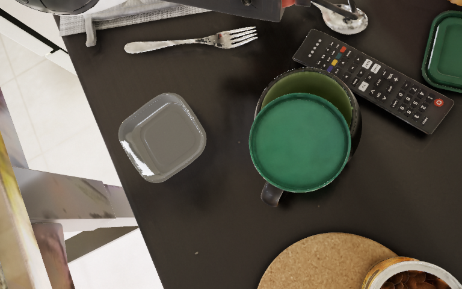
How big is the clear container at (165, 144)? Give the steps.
True span ≈ 9.1 cm
Opposite edges: (130, 159), (195, 115)
Span in the image = sqrt((195 - 130)^2 + (159 - 115)^2) = 78 px
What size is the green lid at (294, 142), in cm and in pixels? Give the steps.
True span ≈ 8.8 cm
Opposite edges: (249, 142), (350, 142)
Span in the image = 350 - 249 = 101 px
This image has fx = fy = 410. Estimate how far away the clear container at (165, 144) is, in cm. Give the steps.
Depth = focal length * true span / span in the image = 410 * 9.1 / 78 = 47.8 cm
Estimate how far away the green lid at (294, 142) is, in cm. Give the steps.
Depth = focal length * true span / span in the image = 410 * 8.8 / 101 = 35.7 cm
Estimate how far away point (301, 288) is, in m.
0.43
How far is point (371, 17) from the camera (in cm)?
47.5
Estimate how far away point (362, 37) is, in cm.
47.4
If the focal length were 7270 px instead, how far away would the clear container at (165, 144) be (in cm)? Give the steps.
Depth = focal length * true span / span in the image = 7270 * 9.1 / 78 = 848.2 cm
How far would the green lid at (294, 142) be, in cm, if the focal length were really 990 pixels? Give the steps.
Depth = focal length * true span / span in the image = 990 * 8.8 / 101 = 86.3 cm
